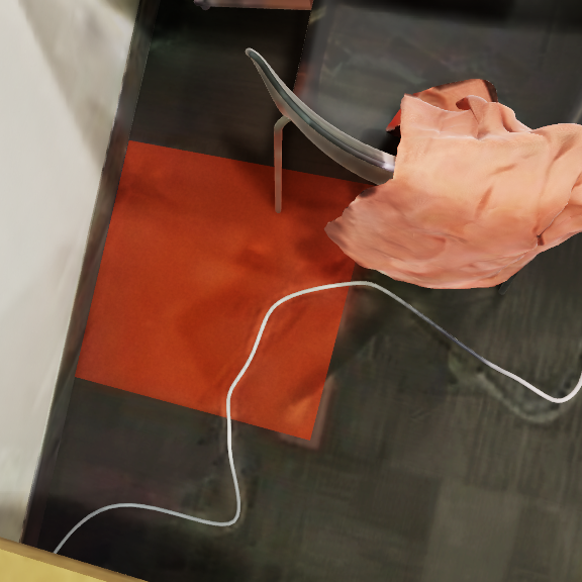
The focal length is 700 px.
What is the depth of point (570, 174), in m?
0.725
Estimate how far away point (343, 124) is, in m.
1.141
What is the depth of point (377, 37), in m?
1.131
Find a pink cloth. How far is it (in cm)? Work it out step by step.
Pixel: (433, 225)
Opposite edges: (398, 146), (559, 243)
Size in the image = √((559 - 398)² + (243 - 146)²) = 188 px
Actual size ≈ 21.9 cm
Distance = focal length × actual size / size in the image = 700 × 21.9 / 188 = 81.5 cm
